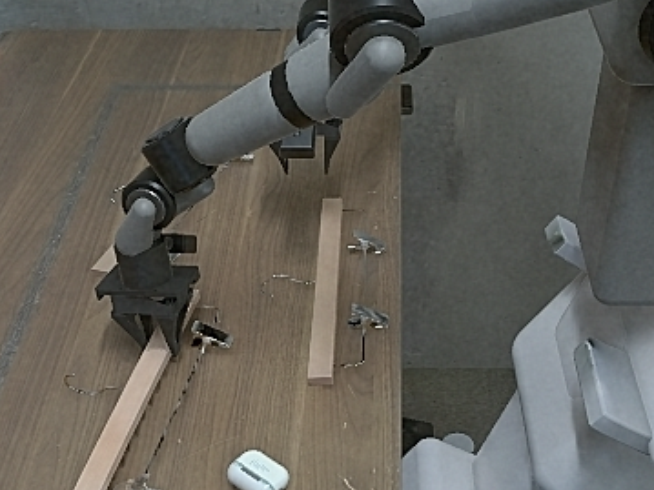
From this vantage point, how far off is the wooden hanger at (325, 317)?
[A] 45 inches
[B] 13 inches
[C] 25 inches
[D] 82 inches
[A] 45 inches
Give the depth of pixel (407, 110) relative to the camera.
[A] 43 inches
[B] 28 inches
[C] 64 inches
[D] 96 inches
[C] 64 inches
Which sits further from the lens, pixel (139, 95) or the white case at (248, 476)?
[A] pixel (139, 95)
[B] the white case at (248, 476)
[A] pixel (139, 95)
Quick check: how far is the white case at (248, 476) from pixel (505, 414)?
[A] 10 inches
[B] 7 inches
[C] 16 inches
[D] 24 inches
[D] 24 inches
Find which of pixel (122, 112) and pixel (93, 398) lies farther from the camera.
[A] pixel (122, 112)
[B] pixel (93, 398)
[A] pixel (122, 112)
Is pixel (277, 135) in excess of 50 inches from the lens?
[A] No
[B] Yes
[A] No
Distance of pixel (228, 421) from the lens?
[A] 183 inches
[B] 19 inches
[C] 86 inches
[D] 41 inches
[D] 41 inches
What's the distance to pixel (505, 414) from the camera position?
[A] 56 inches
[B] 7 inches
[C] 28 inches
[D] 14 inches
[A] 56 inches
